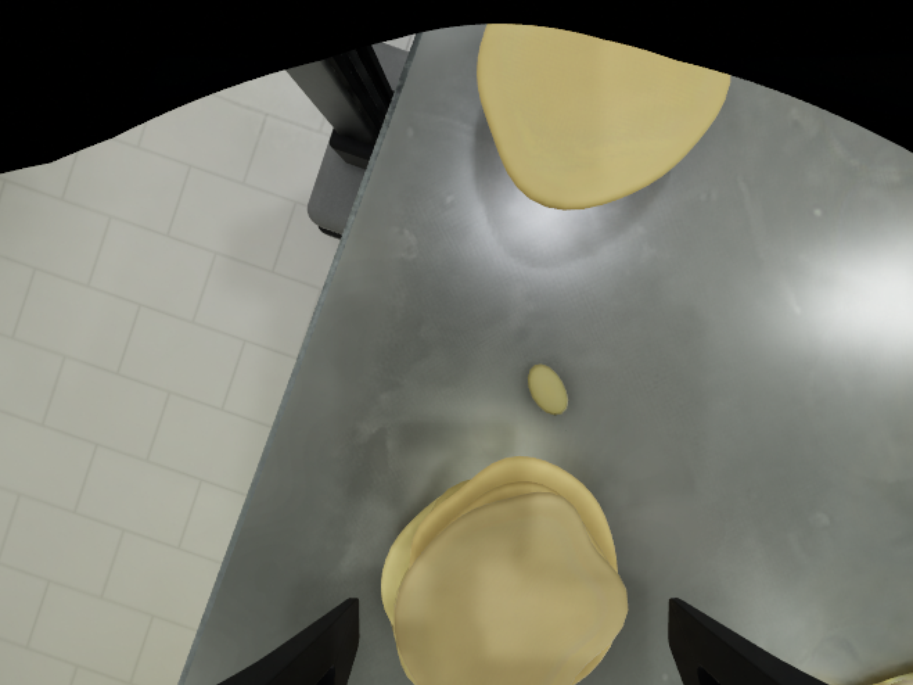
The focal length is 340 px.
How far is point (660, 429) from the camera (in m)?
0.14
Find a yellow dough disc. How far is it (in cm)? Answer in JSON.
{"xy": [489, 656], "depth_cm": 10.6}
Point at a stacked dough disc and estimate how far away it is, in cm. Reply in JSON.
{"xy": [599, 529], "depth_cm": 11.5}
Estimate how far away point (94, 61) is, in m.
0.01
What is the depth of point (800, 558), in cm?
13.7
